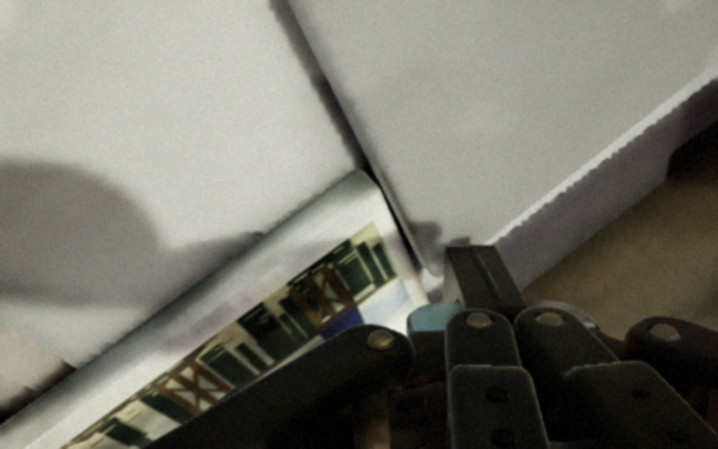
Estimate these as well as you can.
> i need the depth for the spot at (154, 96)
Report lengths in centimetres.
10.5 centimetres
> Is the spot at (376, 121) less than 20 centimetres out from the lens?
Yes
> If I'm looking through this camera, how far away is the spot at (352, 157) in centimetres?
14.0 centimetres
